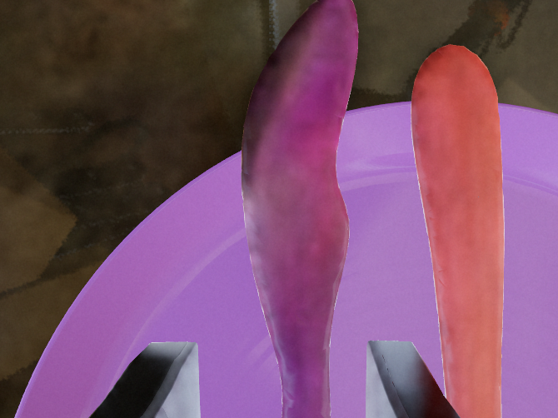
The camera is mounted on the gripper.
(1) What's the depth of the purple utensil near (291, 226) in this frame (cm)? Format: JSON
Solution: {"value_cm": 11.6}
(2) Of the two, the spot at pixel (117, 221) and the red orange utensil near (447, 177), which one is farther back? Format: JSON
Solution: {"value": "spot at pixel (117, 221)"}
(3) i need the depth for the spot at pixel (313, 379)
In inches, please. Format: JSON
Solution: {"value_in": 4.6}
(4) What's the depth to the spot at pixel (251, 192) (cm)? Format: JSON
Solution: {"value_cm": 11.7}
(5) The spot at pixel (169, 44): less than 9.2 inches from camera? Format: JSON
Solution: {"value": true}
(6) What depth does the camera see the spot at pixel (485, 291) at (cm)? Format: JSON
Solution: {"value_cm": 11.7}
